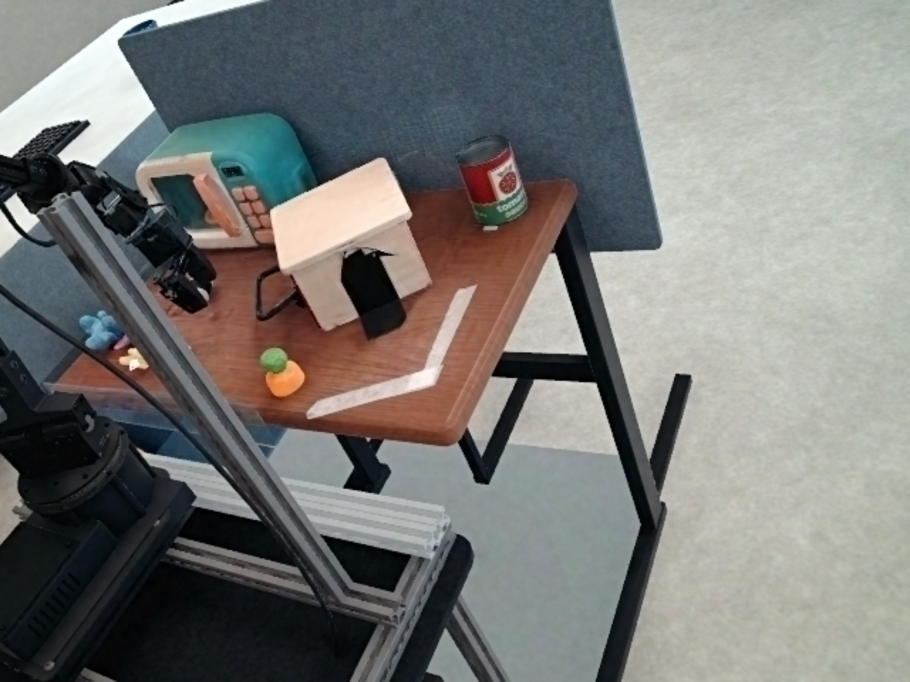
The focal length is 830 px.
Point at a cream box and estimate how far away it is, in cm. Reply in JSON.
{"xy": [361, 247], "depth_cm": 86.3}
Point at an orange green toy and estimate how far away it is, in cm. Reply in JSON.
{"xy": [283, 381], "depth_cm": 84.9}
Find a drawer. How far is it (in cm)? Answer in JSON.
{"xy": [293, 296], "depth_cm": 92.0}
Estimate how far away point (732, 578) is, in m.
1.217
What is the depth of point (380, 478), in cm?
161.1
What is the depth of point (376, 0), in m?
0.912
